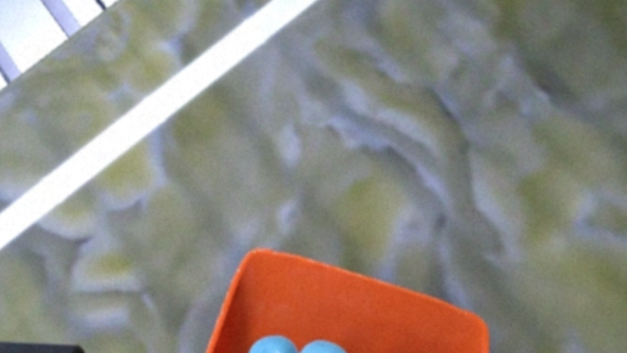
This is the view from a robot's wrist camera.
Let me know whether the spot at (147, 20) is farther from the camera than 400 millimetres.
Answer: No
If I'm looking through this camera, how far away is the spot at (50, 138)?
Answer: 218 millimetres
Estimate depth: the spot at (607, 343).
Answer: 187 millimetres
i need the depth for the spot at (312, 152)
Answer: 208 millimetres
